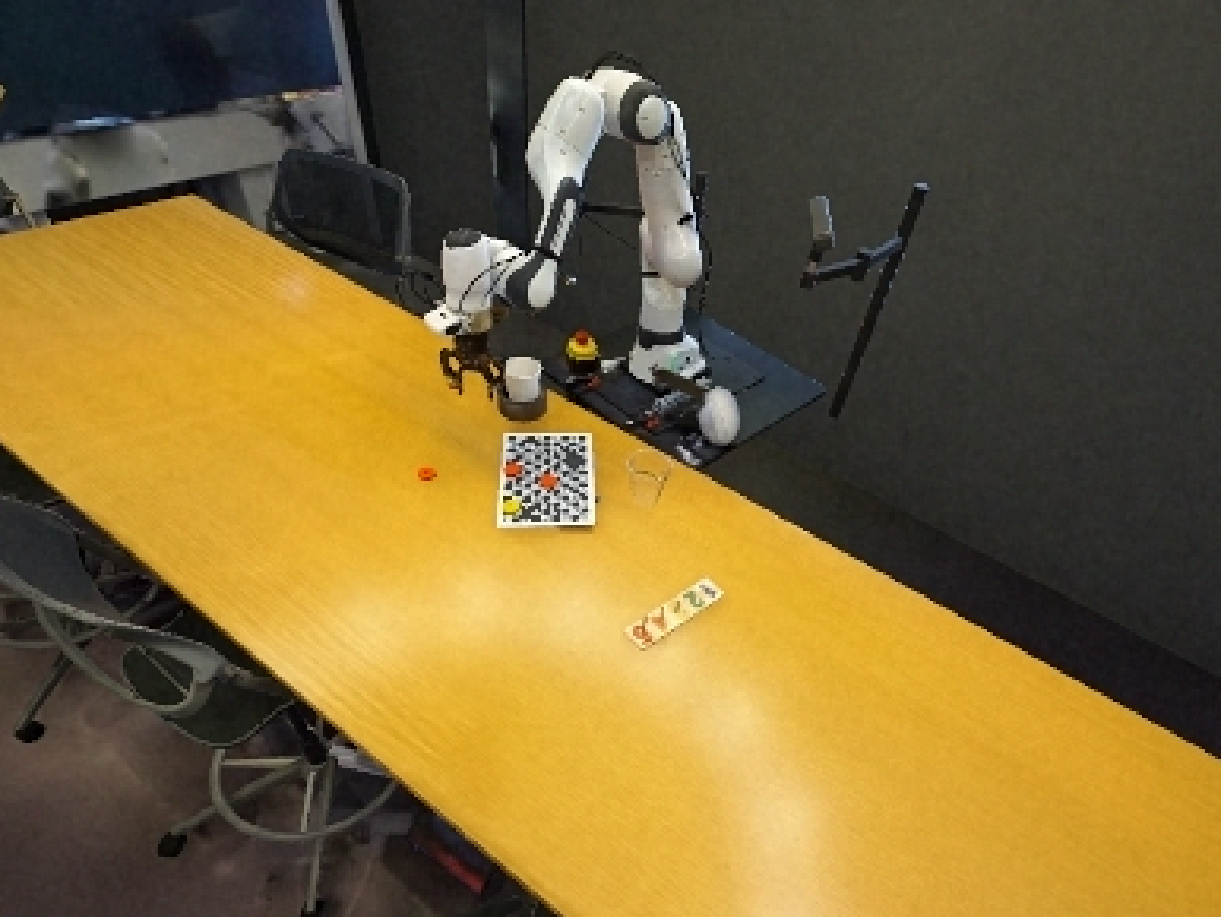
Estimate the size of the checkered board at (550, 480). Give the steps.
Physical span ≈ 20.3 cm
Edges: (500, 480), (594, 480)
Apparent span = 594 - 500 = 94 px
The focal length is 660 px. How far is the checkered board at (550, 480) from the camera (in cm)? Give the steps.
Distance from the camera = focal length * physical span / apparent span = 660 * 20.3 / 94 = 142.5 cm
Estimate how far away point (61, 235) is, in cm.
184.7
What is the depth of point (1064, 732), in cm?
121.7
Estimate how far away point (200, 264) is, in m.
1.85
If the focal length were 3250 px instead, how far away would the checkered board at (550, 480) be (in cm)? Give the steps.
Distance from the camera = focal length * physical span / apparent span = 3250 * 20.3 / 94 = 701.9 cm
